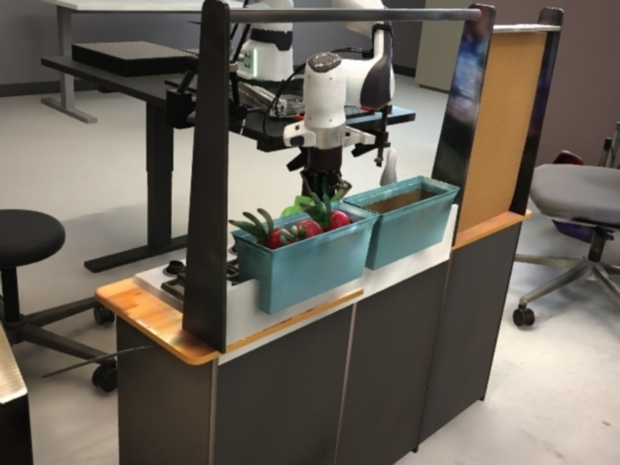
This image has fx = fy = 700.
range to the toy radish located at (335, 217) - 1.22 metres
closest between the light blue rectangular container located at (279, 292) and the office chair located at (554, 198) - The light blue rectangular container
estimated 3D distance, the office chair located at (554, 198) to the point at (121, 382) - 1.79 metres
distance the point at (167, 344) to the light blue rectangular container located at (279, 292) - 0.19 metres
the point at (571, 182) to the point at (121, 382) depth separation - 1.44 metres
closest to lens, the point at (513, 110) or the point at (528, 404) - The point at (513, 110)
the point at (513, 110) / the toy radish located at (335, 217) distance - 0.66 metres
